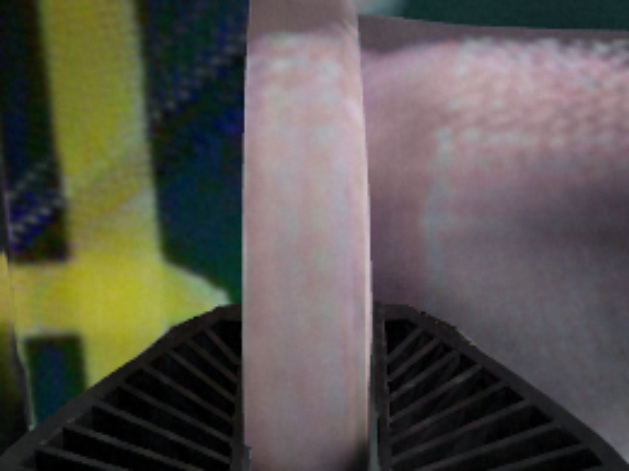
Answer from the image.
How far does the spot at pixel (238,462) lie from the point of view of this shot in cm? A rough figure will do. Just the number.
16

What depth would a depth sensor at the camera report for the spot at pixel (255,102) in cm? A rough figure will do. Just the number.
17

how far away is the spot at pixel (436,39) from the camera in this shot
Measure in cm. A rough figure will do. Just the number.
21

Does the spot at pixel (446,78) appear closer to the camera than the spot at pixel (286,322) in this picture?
No.

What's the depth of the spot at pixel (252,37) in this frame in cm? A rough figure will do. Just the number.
18

